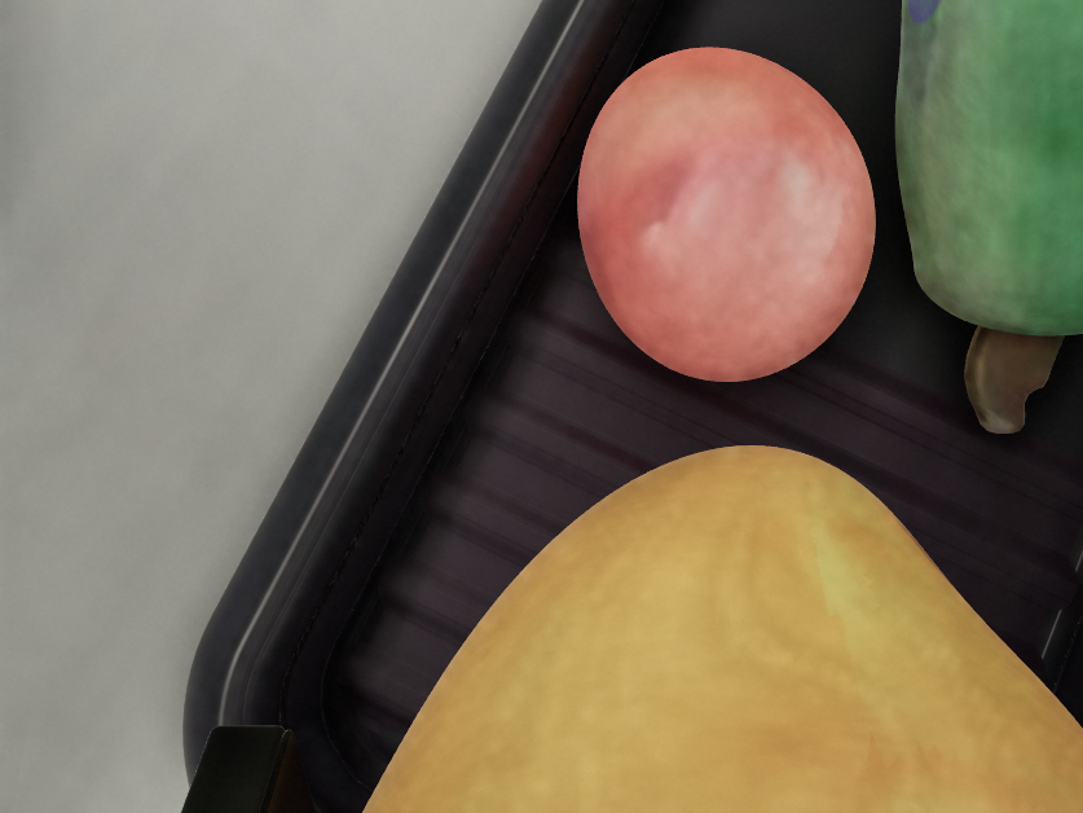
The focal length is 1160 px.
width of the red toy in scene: 5 cm.
